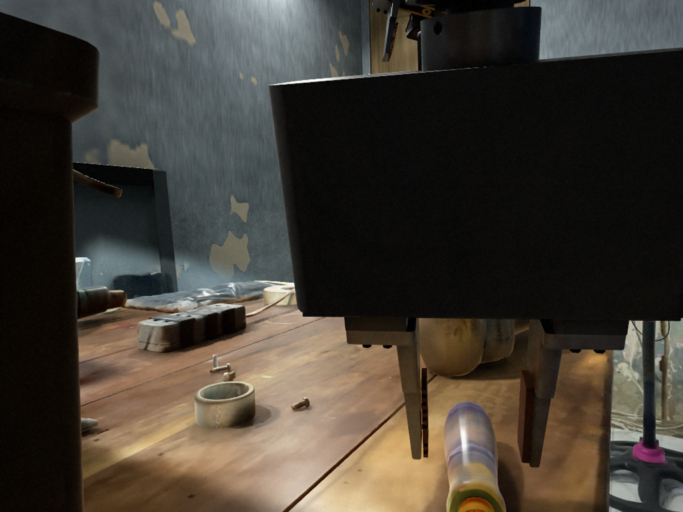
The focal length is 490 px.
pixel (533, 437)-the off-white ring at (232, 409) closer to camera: pixel (533, 437)
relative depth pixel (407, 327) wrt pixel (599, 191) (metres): 0.038
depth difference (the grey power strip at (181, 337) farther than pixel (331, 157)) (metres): 0.351
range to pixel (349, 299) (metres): 0.177
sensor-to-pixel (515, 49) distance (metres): 0.145
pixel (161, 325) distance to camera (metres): 0.502
